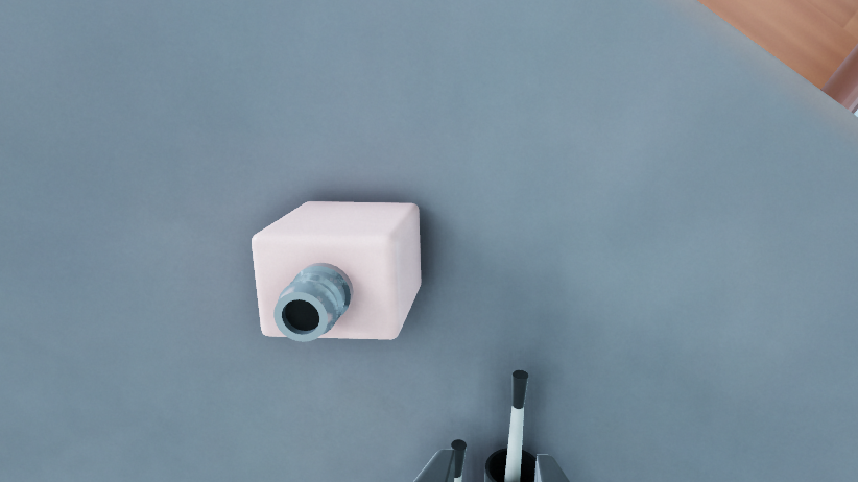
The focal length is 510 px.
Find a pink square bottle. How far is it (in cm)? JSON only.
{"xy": [331, 285], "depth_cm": 10.5}
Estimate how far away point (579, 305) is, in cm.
14.5
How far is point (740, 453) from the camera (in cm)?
15.4
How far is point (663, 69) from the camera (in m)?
0.129
